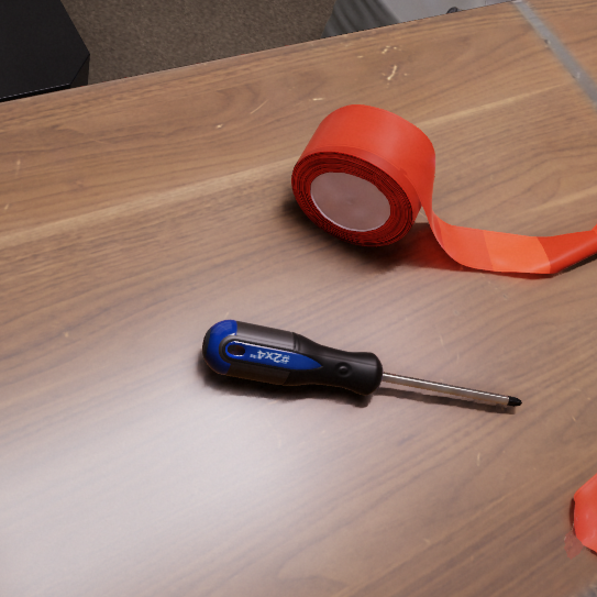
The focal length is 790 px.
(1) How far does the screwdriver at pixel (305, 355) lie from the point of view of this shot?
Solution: 0.480 m.
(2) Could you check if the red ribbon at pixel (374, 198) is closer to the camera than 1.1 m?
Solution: Yes.
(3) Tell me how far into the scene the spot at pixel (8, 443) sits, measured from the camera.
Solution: 0.438 m.
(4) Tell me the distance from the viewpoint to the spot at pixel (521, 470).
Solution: 0.520 m.
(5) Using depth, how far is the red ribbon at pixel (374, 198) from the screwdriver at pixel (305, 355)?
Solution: 0.118 m.
